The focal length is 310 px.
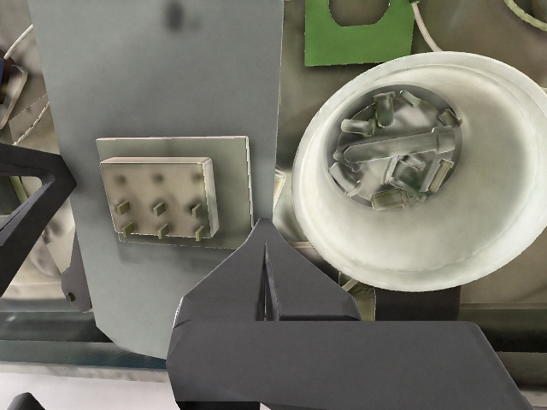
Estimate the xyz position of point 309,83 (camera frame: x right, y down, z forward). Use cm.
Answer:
(2.4, -8.2, 21.4)

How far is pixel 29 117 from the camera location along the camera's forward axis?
0.862 ft

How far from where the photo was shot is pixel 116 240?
0.540ft

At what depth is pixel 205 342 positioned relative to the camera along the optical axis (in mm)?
67

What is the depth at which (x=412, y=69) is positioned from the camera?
0.471 ft

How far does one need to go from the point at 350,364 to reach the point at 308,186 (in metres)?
0.125

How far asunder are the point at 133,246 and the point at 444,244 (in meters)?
0.177

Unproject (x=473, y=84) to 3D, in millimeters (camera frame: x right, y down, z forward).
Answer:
(96, -58, 155)

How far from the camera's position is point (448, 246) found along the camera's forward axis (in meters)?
0.187

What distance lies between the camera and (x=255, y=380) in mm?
63

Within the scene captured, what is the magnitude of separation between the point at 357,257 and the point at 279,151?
97 millimetres

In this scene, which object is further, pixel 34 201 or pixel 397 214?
pixel 397 214

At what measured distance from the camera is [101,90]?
0.444 feet

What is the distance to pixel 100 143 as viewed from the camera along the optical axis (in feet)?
0.460

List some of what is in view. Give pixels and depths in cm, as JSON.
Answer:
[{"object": "flat green plate", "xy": [397, 21], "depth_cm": 18.7}, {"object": "cream socket block", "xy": [149, 199], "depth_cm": 13.4}]

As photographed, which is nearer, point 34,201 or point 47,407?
point 34,201

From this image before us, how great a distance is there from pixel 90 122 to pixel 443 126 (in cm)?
19.6
